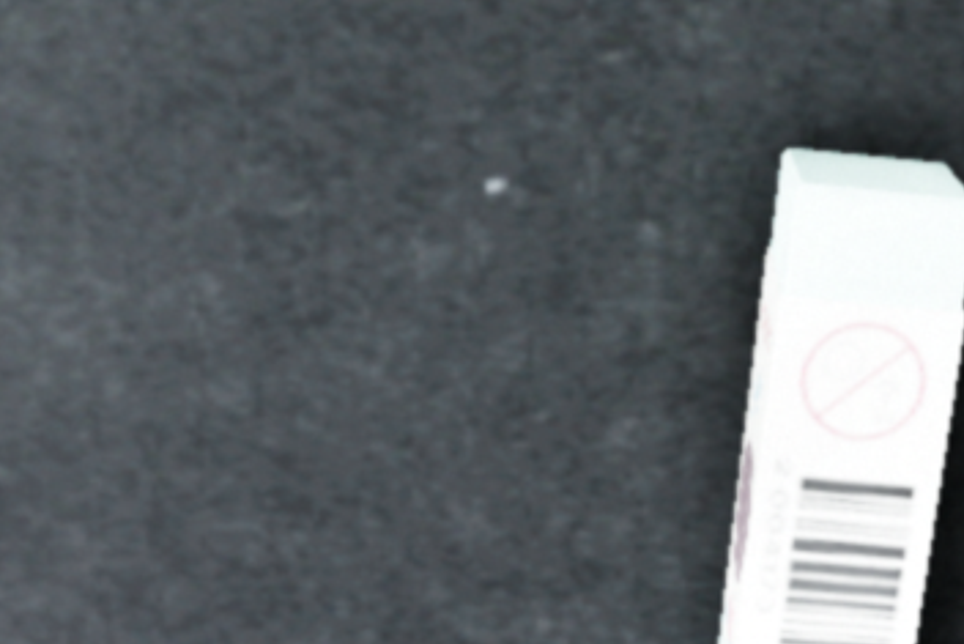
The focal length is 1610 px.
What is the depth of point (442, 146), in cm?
13.7
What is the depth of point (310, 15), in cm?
13.4
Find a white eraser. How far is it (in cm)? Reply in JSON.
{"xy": [866, 404], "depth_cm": 12.8}
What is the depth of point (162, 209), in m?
0.14
